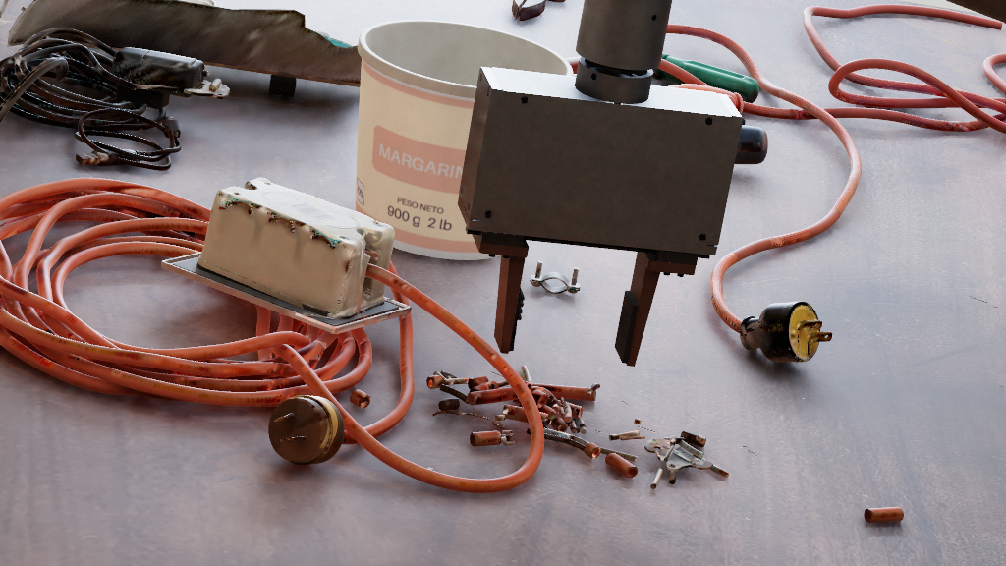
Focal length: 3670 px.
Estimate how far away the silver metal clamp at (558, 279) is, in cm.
228.4
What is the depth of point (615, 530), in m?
1.94
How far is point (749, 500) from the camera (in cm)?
201.1
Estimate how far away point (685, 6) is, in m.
2.93
